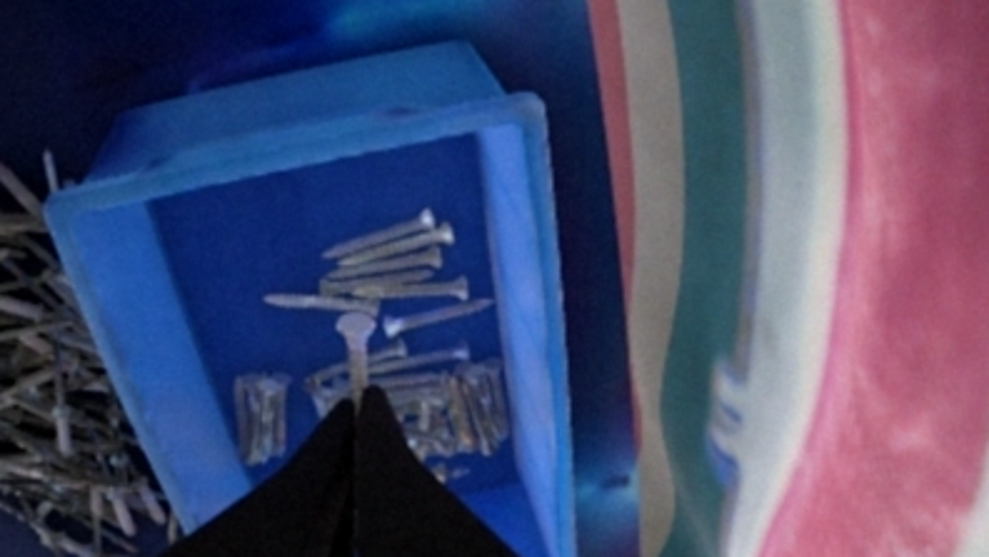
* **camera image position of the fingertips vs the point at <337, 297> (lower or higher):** Lower.
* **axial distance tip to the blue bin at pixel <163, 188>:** 1.8 cm.
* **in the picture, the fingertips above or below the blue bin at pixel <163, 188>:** Below.
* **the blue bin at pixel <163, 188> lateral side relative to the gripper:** Left.
